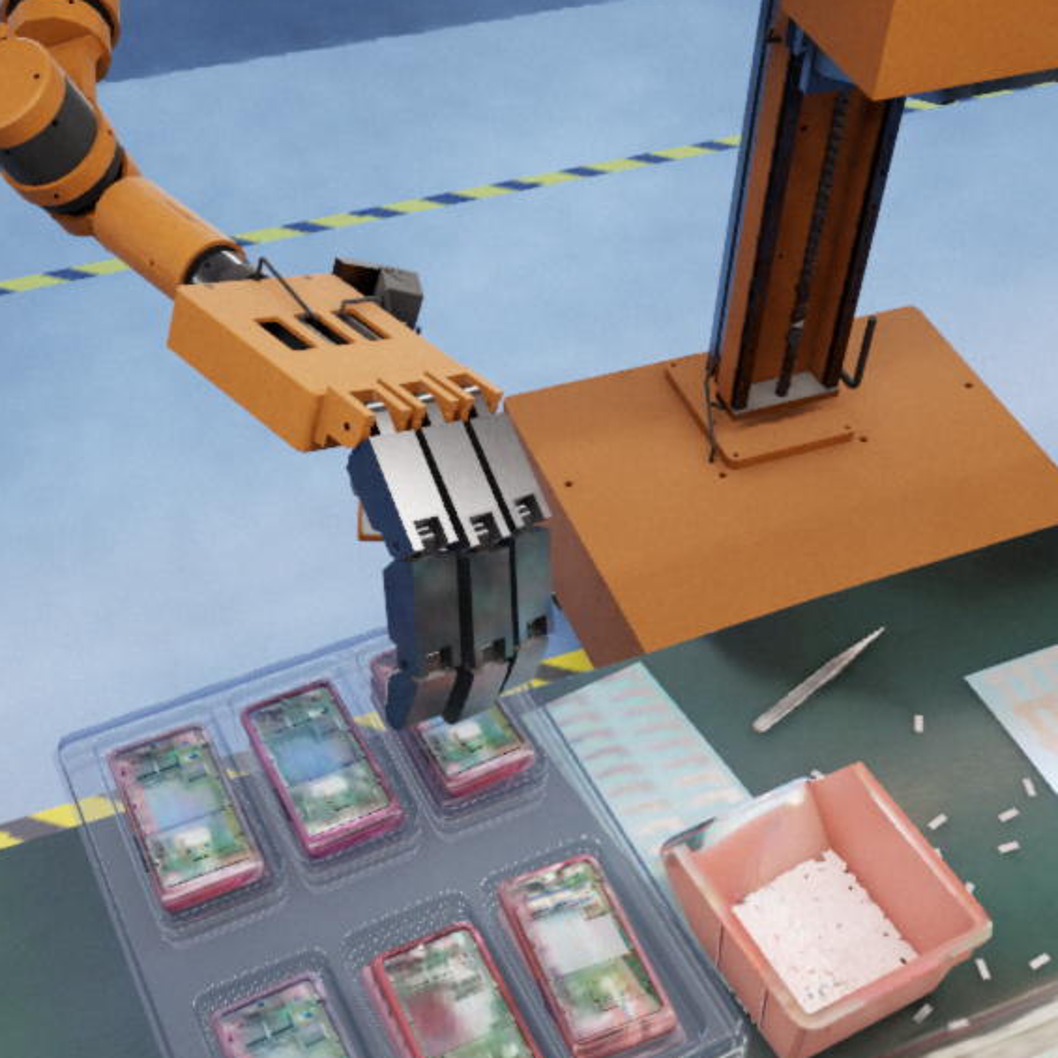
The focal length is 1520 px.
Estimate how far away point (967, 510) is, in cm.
173.4
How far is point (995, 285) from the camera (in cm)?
255.8
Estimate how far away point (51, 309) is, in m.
2.40
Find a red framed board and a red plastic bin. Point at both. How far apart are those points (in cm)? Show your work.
Red framed board: at (555, 918), depth ~ 88.2 cm
Red plastic bin: at (740, 852), depth ~ 94.1 cm
Difference in the image plane ~ 11.9 cm
Depth difference = 94.1 - 88.2 = 5.9 cm
Distance = sqrt(difference in the image plane**2 + depth difference**2) = sqrt(11.9**2 + 5.9**2) = 13.3 cm
